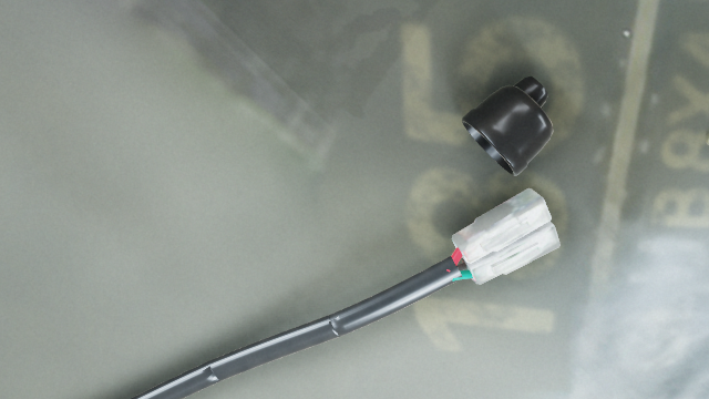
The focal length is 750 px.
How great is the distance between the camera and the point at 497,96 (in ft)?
0.589

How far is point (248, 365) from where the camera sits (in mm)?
209

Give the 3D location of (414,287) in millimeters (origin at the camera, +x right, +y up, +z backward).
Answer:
(16, -23, -199)

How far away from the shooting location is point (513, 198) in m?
0.201

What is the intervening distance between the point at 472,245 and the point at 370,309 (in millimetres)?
32

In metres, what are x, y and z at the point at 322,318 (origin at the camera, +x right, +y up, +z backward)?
(-0.009, -0.032, -0.203)

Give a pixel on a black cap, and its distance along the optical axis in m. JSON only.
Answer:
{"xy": [511, 123], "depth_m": 0.175}

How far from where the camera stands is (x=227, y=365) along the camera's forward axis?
0.686ft

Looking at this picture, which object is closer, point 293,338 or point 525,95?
point 525,95

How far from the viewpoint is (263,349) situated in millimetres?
207

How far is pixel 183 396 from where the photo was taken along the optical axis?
21.3 cm

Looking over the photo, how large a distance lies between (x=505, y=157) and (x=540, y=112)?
0.043 ft

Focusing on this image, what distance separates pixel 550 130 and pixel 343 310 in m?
0.071

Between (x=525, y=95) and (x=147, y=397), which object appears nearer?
(x=525, y=95)

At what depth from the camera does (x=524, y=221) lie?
0.639 ft

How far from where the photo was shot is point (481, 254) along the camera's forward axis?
19.7 cm

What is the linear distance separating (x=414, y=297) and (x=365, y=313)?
1.4 cm
